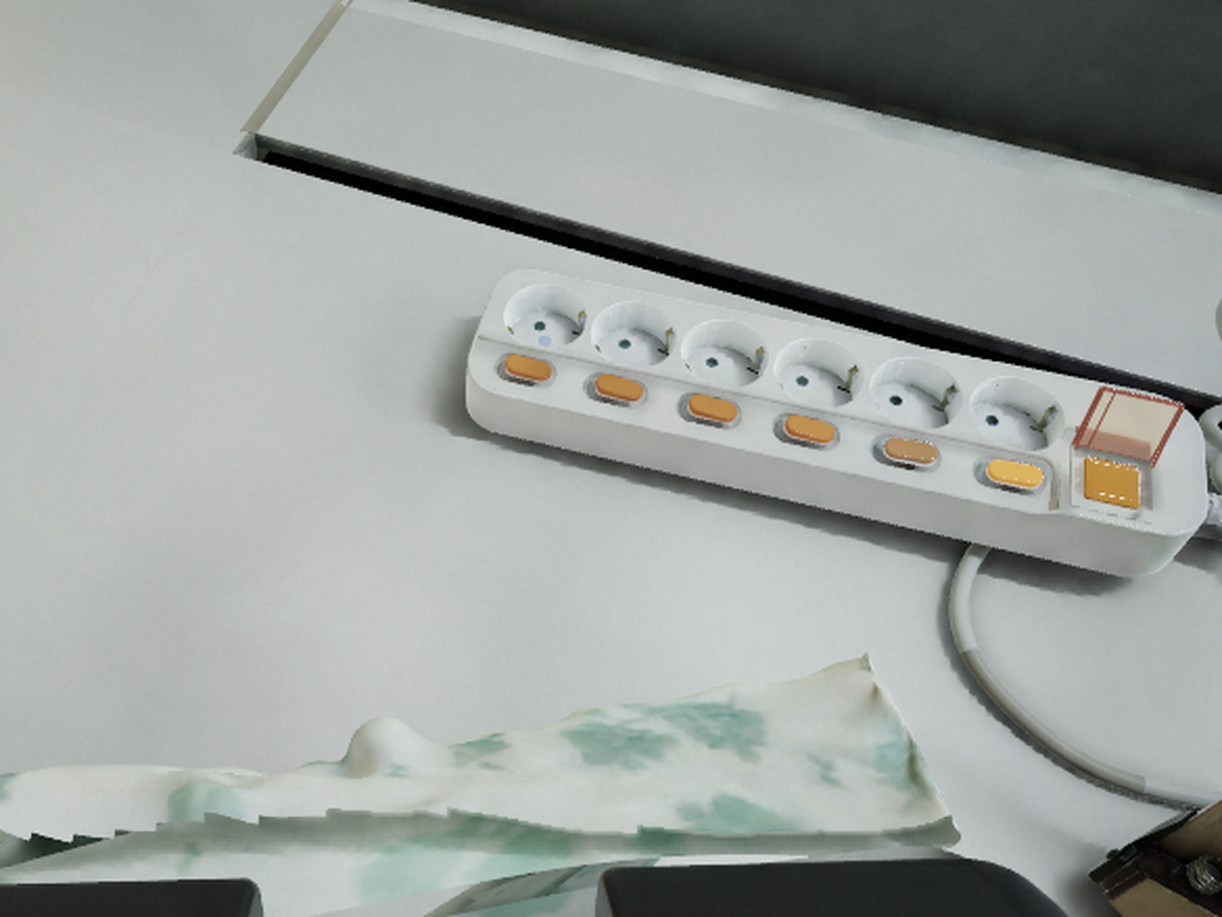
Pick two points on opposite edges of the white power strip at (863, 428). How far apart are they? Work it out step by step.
True span ~ 8.1 cm
Endpoints: (845, 513), (883, 340)
Span in pixels = sqrt((883 - 845)**2 + (513 - 340)**2) = 177 px
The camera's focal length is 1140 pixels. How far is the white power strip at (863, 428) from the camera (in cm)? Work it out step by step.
Distance = focal length * true span / span in pixels = 1140 * 8.1 / 177 = 52.2 cm
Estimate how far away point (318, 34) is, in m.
0.72
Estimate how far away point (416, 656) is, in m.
0.48
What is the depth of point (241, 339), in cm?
57.8
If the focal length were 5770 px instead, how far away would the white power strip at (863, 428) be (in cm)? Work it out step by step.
Distance = focal length * true span / span in pixels = 5770 * 8.1 / 177 = 264.1 cm
